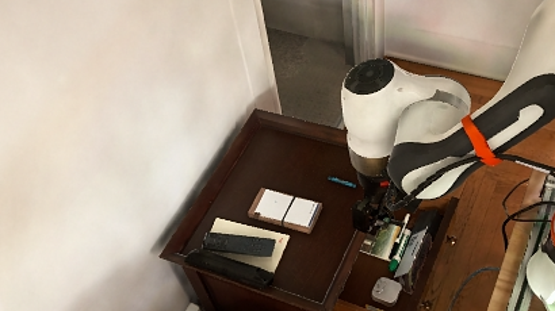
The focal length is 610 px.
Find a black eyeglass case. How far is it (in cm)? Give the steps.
Position in the image: (241, 275)
Edge pixels: (188, 253), (273, 282)
Size in pixels = √((273 - 188)² + (282 - 253)²) = 90 px
Real size ≈ 20.8 cm
Distance from the camera = focal length · real size / size in pixels = 610 · 20.8 / 90 = 141.0 cm
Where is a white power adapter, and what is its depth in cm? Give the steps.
Position in the image: (382, 288)
Edge pixels: (374, 285), (397, 297)
Size in pixels = √((397 - 374)² + (297 - 285)²) = 26 px
Real size ≈ 5.9 cm
Distance from the camera = focal length · real size / size in pixels = 610 · 5.9 / 26 = 138.4 cm
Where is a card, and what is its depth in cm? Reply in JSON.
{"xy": [408, 253], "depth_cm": 146.8}
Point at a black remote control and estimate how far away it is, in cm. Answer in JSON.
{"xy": [217, 238], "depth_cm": 143.1}
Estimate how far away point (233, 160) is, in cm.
157.6
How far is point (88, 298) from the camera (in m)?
1.285
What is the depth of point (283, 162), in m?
1.573
